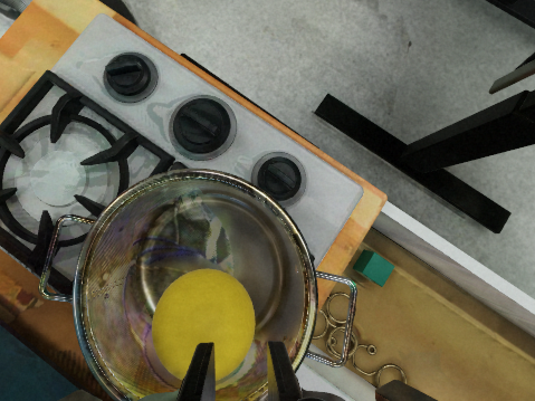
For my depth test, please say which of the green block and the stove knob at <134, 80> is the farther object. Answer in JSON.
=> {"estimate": "green block"}
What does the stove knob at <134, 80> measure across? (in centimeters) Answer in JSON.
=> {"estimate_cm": 3.8}
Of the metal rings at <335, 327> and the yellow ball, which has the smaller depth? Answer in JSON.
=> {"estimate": "yellow ball"}
